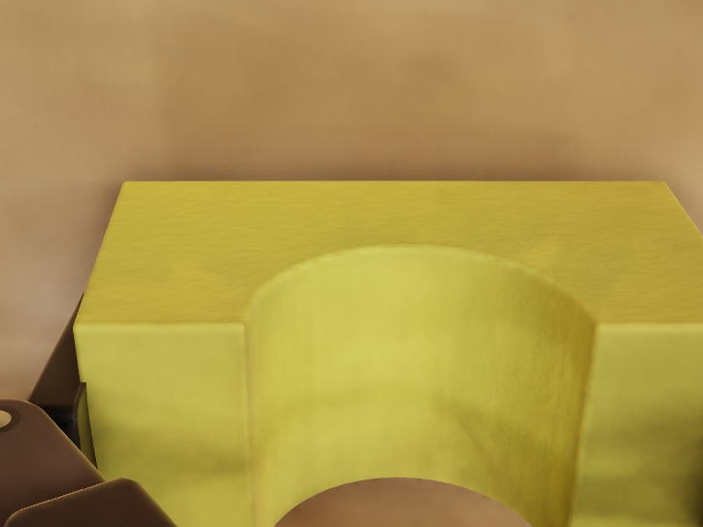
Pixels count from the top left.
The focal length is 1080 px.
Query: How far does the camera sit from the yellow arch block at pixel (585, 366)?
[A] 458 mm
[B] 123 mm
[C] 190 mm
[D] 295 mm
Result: B
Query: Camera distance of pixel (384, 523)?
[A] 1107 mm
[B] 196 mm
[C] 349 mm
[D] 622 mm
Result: B
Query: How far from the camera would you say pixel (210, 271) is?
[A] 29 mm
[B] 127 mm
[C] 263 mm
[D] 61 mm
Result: B
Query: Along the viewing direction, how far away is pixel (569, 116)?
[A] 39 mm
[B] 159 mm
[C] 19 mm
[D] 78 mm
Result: B
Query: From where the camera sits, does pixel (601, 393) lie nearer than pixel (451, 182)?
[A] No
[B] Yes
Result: B
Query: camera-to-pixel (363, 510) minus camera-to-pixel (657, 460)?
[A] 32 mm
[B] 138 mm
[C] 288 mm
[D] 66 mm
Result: D
